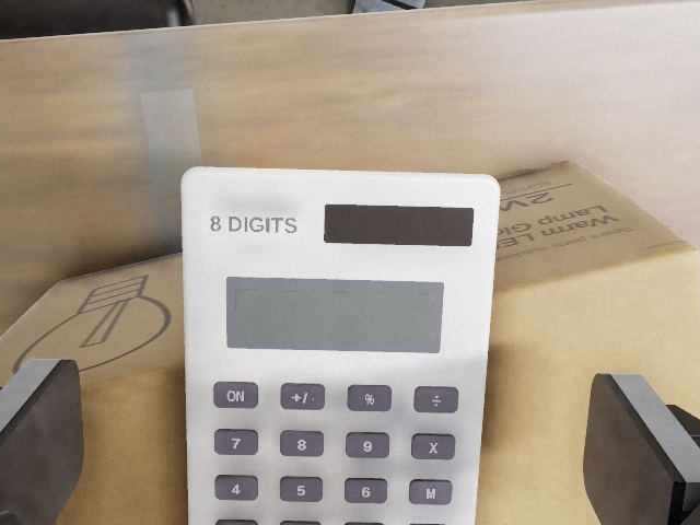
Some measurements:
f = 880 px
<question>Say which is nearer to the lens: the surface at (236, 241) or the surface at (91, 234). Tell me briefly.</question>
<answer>The surface at (236, 241).</answer>
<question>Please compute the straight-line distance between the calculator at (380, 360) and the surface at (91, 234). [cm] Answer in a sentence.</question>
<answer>My estimate is 12.4 cm.</answer>
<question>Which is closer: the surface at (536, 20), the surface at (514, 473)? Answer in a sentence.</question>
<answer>The surface at (514, 473) is nearer the lens.</answer>
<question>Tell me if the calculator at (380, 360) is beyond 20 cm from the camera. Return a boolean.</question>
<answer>False</answer>
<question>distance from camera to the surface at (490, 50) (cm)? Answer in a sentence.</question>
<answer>Its depth is about 23.6 cm.</answer>
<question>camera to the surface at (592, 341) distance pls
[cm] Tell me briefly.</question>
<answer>16.4 cm.</answer>
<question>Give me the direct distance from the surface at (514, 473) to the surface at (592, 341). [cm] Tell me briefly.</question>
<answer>Roughly 3.0 cm.</answer>
